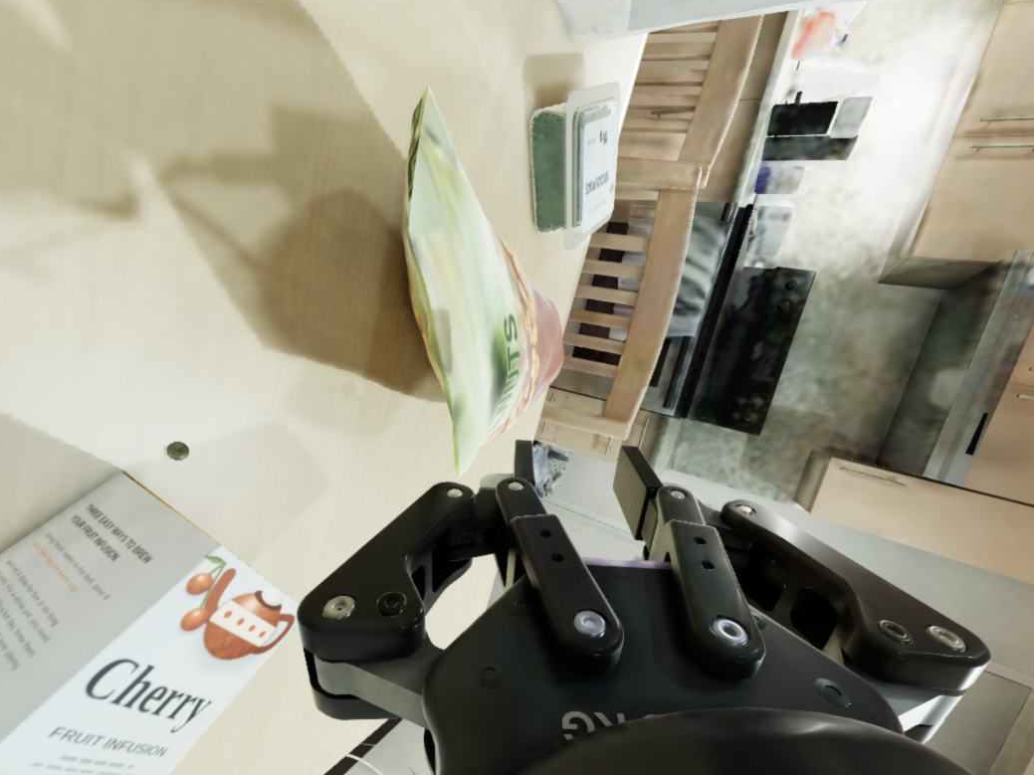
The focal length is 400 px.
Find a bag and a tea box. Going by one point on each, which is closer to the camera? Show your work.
Bag: at (495, 329), depth ≈ 22.5 cm
Tea box: at (65, 738), depth ≈ 12.7 cm
Comparison: 12.7 < 22.5
Answer: tea box
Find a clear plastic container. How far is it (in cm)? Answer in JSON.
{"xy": [574, 169], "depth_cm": 38.9}
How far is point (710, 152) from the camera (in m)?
0.690
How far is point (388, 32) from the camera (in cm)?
24.1
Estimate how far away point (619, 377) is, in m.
0.755
